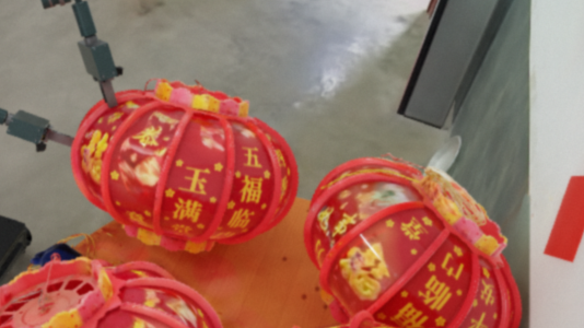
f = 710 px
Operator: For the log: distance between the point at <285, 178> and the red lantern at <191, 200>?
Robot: about 0.31 m
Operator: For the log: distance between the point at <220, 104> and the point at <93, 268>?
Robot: about 0.57 m
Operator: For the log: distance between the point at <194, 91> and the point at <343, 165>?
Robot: about 0.49 m
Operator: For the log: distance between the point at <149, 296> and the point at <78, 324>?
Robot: about 0.16 m
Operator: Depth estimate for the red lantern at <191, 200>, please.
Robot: about 1.67 m
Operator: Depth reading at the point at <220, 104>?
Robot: about 1.79 m
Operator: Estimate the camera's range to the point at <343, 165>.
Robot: about 1.87 m
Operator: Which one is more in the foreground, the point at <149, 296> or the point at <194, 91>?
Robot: the point at <149, 296>
